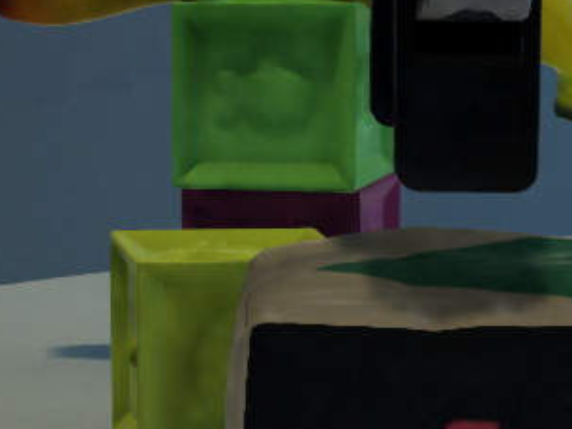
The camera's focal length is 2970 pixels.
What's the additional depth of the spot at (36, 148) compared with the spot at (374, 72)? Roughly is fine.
approx. 135 cm
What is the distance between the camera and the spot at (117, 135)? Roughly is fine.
approx. 191 cm
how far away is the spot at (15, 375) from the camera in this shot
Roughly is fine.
approx. 86 cm
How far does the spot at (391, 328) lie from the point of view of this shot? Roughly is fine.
approx. 46 cm
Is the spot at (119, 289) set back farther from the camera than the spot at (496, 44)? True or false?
true
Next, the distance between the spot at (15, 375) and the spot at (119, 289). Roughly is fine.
approx. 11 cm
